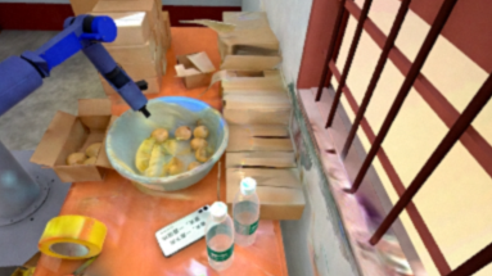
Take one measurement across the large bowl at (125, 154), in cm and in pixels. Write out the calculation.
Actual size ≈ 33.3 cm
Edges: (105, 143), (227, 143)
Size in the image = 227 − 105 = 122 px
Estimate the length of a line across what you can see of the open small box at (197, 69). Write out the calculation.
Actual size ≈ 14.9 cm
Edges: (177, 73), (214, 67)
Size in the image = √((214 − 177)² + (73 − 67)²) = 37 px
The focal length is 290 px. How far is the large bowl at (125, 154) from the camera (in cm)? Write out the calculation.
Depth = focal length × actual size ÷ size in the image = 290 × 33.3 ÷ 122 = 79.2 cm
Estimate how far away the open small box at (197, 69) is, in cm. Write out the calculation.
Depth = focal length × actual size ÷ size in the image = 290 × 14.9 ÷ 37 = 116.8 cm
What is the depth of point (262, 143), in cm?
87.1
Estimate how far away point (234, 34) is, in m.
1.07
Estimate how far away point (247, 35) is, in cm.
106.4
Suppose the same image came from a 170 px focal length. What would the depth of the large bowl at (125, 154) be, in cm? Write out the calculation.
Depth = focal length × actual size ÷ size in the image = 170 × 33.3 ÷ 122 = 46.4 cm
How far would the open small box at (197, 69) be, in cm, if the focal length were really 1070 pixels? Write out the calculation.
Depth = focal length × actual size ÷ size in the image = 1070 × 14.9 ÷ 37 = 430.9 cm
